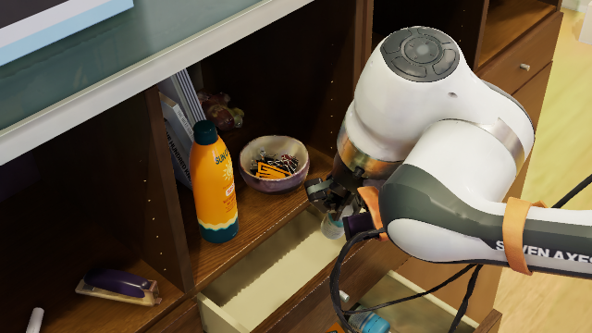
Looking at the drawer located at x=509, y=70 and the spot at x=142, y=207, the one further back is the drawer located at x=509, y=70.
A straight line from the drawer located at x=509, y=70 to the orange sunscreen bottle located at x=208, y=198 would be 30.9 inches long.
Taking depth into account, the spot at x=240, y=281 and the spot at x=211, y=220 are 7.0 inches apart.
